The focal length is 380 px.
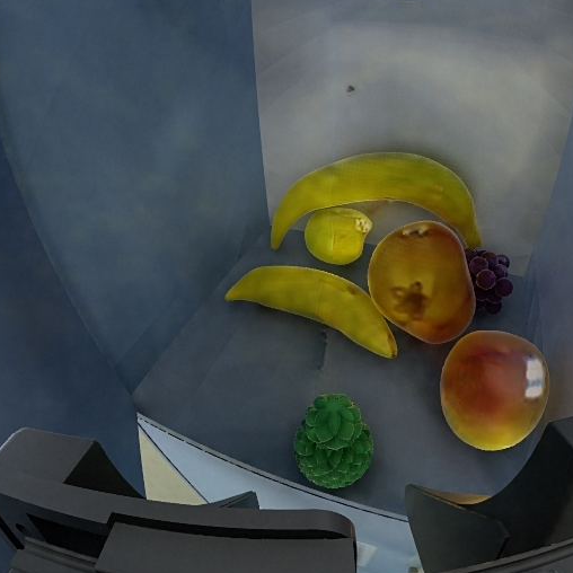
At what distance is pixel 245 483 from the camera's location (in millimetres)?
242

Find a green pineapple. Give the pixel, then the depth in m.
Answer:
[322,438], 0.158 m

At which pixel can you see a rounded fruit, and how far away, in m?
(413, 274), 0.219 m

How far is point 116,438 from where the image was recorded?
18.3cm

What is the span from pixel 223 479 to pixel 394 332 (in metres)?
0.173

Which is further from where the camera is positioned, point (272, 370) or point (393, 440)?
point (272, 370)

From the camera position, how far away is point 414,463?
0.196 metres

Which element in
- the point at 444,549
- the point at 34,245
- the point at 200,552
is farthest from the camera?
the point at 34,245

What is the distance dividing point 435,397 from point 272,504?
148 mm

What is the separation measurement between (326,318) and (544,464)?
0.723 ft

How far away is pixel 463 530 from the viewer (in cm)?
7.5

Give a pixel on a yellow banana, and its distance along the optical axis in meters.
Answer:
[421, 172], 0.260 meters

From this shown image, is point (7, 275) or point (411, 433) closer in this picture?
point (7, 275)

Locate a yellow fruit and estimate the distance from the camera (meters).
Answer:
(341, 306), 0.256 meters

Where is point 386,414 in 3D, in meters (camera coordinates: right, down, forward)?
(0.061, 0.081, 0.224)

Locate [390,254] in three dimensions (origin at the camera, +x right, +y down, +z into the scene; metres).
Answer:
(0.065, -0.020, 0.230)

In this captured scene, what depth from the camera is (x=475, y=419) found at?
163mm

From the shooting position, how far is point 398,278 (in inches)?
8.84

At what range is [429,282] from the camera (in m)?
0.216

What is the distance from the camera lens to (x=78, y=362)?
166mm
